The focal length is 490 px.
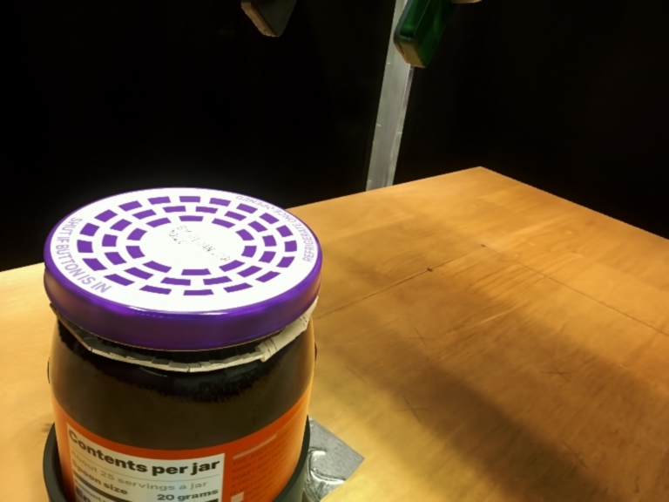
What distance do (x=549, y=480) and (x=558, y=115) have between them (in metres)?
0.540

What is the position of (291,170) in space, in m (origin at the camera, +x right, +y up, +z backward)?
(-0.071, 0.134, -0.820)

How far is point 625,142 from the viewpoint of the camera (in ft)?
2.040

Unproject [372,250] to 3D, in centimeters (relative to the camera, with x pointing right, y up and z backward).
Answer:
(3.3, 0.0, -42.9)

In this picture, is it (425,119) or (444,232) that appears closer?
(444,232)

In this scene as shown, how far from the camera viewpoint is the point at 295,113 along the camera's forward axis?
30.48 inches

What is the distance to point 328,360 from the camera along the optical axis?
0.296m

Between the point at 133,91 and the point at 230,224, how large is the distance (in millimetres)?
540

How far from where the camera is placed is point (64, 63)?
1.782ft

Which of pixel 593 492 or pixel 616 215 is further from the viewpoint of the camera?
pixel 616 215

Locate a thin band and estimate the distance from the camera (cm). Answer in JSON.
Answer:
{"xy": [286, 338], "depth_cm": 12.1}

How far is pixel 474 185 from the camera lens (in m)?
0.627

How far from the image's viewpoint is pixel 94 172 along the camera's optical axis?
61.6 cm

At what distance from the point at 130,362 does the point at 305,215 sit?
37.1 centimetres

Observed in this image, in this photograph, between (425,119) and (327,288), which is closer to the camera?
(327,288)

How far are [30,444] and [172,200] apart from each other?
0.501ft

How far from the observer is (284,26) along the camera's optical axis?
0.195 m

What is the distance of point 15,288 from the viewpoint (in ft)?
1.023
